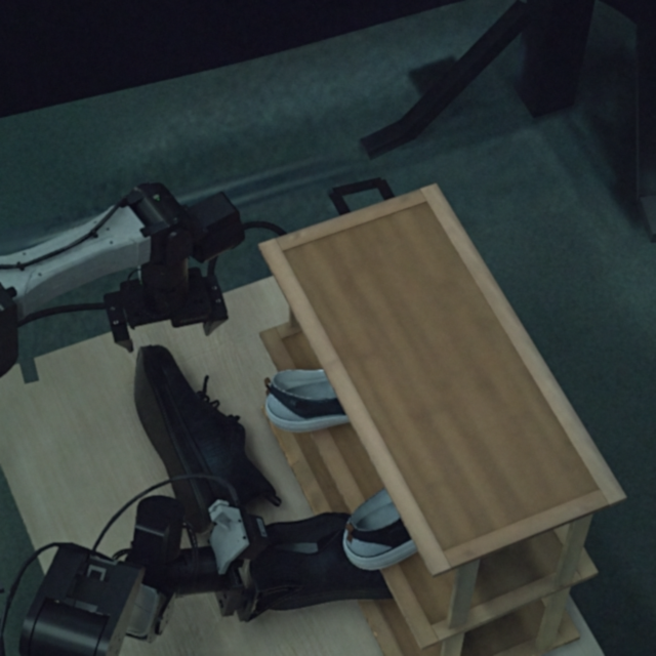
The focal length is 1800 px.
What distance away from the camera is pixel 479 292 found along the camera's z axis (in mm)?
2081

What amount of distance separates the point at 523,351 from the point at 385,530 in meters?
0.257

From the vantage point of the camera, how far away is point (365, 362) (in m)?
2.024

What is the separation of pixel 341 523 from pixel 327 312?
1.011ft

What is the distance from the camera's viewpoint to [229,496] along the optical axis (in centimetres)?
227.4

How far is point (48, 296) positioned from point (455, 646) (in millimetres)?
619

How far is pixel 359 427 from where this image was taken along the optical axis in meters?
1.973

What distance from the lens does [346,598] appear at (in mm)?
2221

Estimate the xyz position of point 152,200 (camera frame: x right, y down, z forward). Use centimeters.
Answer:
(-20.1, -14.6, 205.9)

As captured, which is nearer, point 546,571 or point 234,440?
point 546,571

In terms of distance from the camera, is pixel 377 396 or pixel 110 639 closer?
pixel 110 639

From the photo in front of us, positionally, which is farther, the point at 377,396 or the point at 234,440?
the point at 234,440

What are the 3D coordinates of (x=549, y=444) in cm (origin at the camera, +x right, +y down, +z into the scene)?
(24.3, 12.8, 197.0)

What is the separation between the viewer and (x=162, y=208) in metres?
2.052

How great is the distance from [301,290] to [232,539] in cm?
30.6

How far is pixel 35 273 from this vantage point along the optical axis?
6.487 ft

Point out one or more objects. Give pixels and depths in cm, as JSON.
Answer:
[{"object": "black sneaker", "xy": [209, 448], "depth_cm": 229.7}]

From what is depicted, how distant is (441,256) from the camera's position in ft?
6.917
